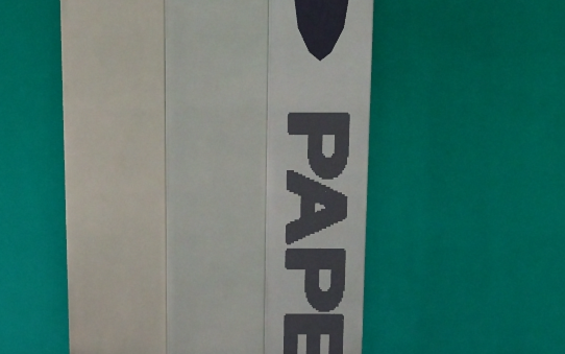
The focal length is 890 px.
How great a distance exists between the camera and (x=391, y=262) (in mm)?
132

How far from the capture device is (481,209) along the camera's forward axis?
5.17 inches

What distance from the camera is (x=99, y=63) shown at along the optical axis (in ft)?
0.271

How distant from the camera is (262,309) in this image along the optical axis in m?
0.088

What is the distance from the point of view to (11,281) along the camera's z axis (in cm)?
12.7

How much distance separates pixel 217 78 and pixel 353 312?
27mm

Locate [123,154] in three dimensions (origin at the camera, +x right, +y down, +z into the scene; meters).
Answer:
(-0.015, -0.002, 0.084)

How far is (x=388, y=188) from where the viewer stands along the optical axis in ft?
0.424

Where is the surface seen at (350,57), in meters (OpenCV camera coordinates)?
(0.006, -0.011, 0.085)

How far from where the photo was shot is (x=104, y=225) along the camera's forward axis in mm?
85

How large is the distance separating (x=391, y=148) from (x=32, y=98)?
0.051m

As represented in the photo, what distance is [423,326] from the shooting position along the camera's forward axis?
0.443 feet

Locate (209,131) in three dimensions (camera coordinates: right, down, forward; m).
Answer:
(-0.007, -0.004, 0.085)

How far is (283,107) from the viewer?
0.085 meters

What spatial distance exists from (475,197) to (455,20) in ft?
0.084

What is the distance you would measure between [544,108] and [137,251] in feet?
0.224
